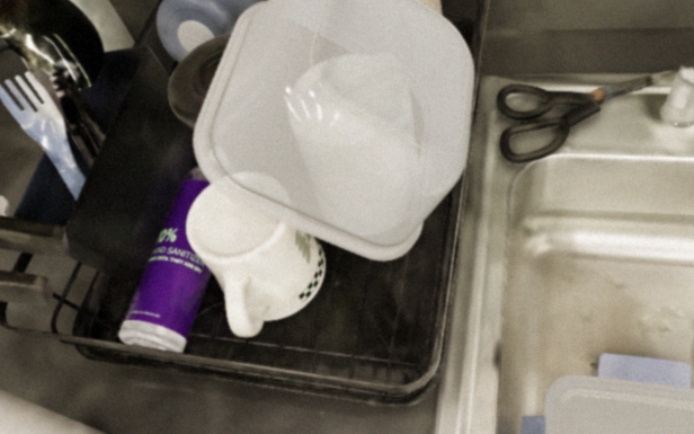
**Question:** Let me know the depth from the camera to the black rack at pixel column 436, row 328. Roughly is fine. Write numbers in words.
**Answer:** thirty-four centimetres

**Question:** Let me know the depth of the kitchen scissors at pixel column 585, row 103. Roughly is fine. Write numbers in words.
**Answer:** fifty-four centimetres

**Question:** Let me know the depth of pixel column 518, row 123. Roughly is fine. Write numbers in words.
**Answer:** fifty-six centimetres

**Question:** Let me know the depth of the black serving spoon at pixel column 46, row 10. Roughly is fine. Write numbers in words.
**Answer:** forty-one centimetres

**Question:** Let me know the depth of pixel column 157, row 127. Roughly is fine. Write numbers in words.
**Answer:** forty-seven centimetres

